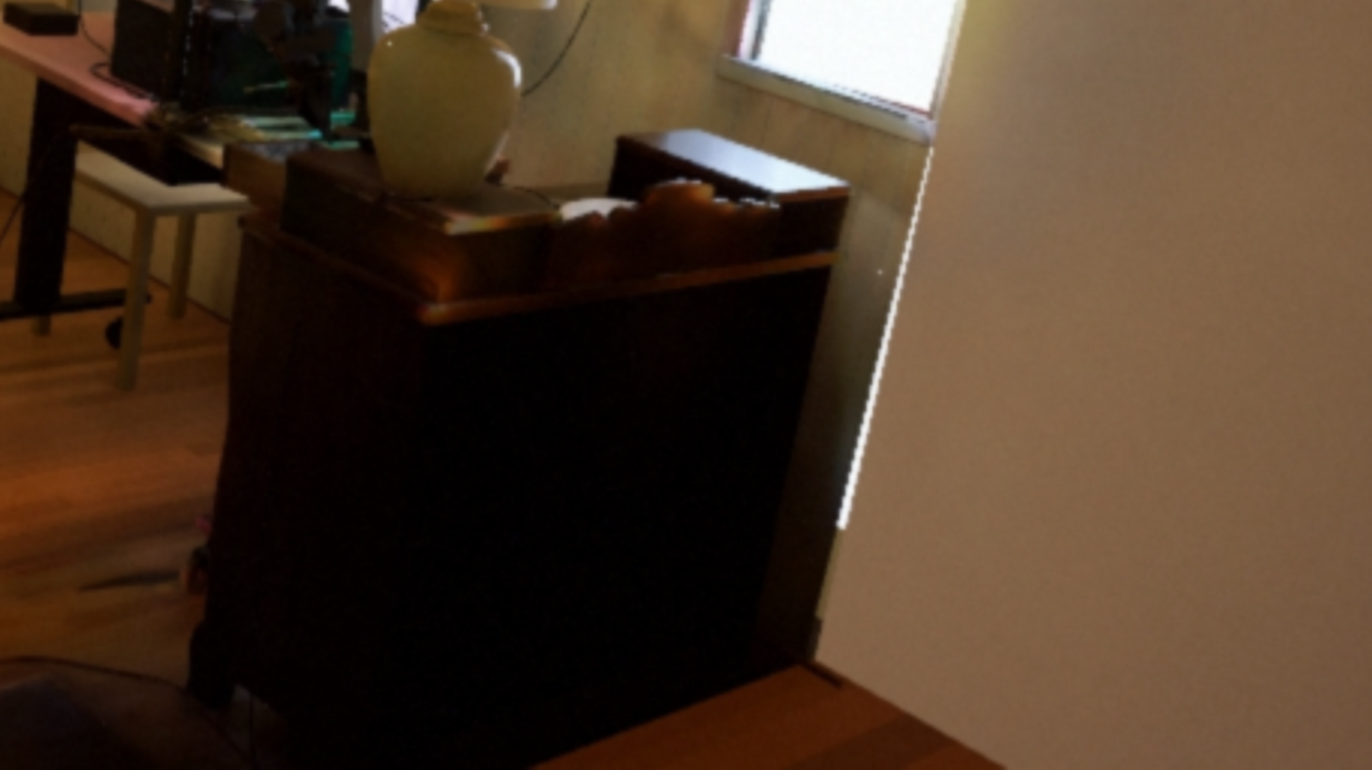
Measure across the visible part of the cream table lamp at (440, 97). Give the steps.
Real span ≈ 22.3 cm
Edge pixels: (367, 97), (519, 97)
Span in pixels = 519 − 367 = 152 px
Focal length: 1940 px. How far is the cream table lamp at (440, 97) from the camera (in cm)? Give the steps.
Depth = focal length × real span / span in pixels = 1940 × 22.3 / 152 = 284.6 cm
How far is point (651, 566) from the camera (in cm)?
338.5
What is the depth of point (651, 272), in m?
3.104
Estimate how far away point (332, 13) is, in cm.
397.1
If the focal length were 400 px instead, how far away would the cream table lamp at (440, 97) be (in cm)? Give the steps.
Depth = focal length × real span / span in pixels = 400 × 22.3 / 152 = 58.7 cm
